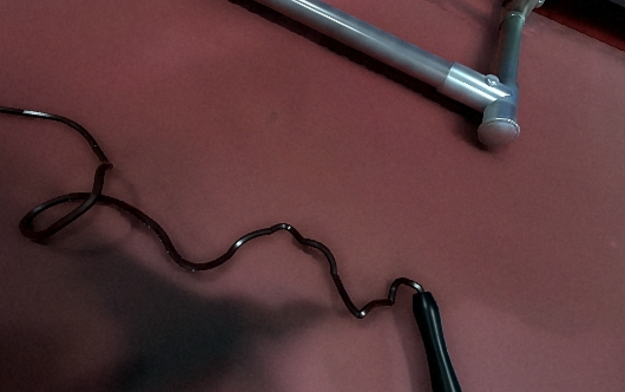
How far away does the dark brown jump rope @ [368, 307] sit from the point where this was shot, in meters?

0.174

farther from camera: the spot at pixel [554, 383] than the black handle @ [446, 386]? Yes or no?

yes

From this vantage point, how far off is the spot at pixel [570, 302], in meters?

0.220

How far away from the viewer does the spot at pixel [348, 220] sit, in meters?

0.221

